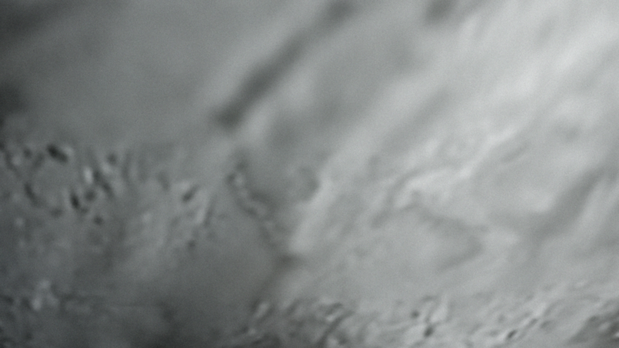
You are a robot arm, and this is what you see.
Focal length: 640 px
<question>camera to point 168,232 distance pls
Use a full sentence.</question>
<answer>In this image, the depth of point 168,232 is roughly 8.9 cm.</answer>
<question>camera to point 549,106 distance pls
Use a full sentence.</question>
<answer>In this image, the depth of point 549,106 is roughly 7.9 cm.</answer>
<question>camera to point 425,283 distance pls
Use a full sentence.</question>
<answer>In this image, the depth of point 425,283 is roughly 9.4 cm.</answer>
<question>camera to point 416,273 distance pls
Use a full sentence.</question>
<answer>In this image, the depth of point 416,273 is roughly 9.3 cm.</answer>
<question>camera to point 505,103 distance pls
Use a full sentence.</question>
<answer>In this image, the depth of point 505,103 is roughly 7.9 cm.</answer>
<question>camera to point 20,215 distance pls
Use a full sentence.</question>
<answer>In this image, the depth of point 20,215 is roughly 8.8 cm.</answer>
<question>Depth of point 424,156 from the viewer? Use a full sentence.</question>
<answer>The distance from the camera to point 424,156 comes out to 8.3 cm.</answer>
